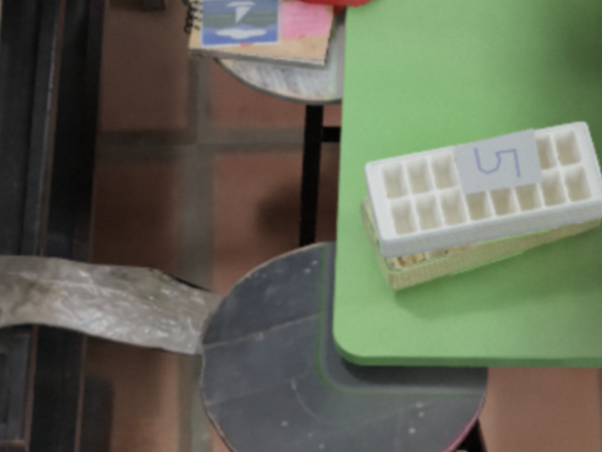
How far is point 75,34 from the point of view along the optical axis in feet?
16.149

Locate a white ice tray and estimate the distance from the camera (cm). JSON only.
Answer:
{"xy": [416, 202], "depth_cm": 404.2}

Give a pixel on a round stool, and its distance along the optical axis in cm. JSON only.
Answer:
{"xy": [389, 413], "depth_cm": 409.1}

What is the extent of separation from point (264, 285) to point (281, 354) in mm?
90

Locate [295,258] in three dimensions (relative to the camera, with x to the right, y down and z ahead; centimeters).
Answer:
(-0.7, 3.5, 419.9)

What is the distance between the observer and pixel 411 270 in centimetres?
406.5

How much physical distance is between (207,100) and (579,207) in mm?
1159

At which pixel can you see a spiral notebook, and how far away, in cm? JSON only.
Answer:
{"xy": [271, 24], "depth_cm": 434.3}

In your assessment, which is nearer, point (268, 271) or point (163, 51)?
point (268, 271)

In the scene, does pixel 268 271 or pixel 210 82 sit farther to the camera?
pixel 210 82

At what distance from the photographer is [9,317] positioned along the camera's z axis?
13.669ft

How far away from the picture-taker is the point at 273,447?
4077mm

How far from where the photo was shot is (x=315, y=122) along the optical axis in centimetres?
447.2

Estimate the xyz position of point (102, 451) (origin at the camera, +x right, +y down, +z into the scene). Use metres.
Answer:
(-0.252, 0.285, 4.825)

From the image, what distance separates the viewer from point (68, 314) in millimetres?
4165

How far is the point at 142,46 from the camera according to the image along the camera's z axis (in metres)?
5.146

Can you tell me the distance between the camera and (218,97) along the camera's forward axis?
5.096 metres

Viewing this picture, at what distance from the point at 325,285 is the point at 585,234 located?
11.42 inches

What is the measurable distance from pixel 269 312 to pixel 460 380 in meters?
0.226
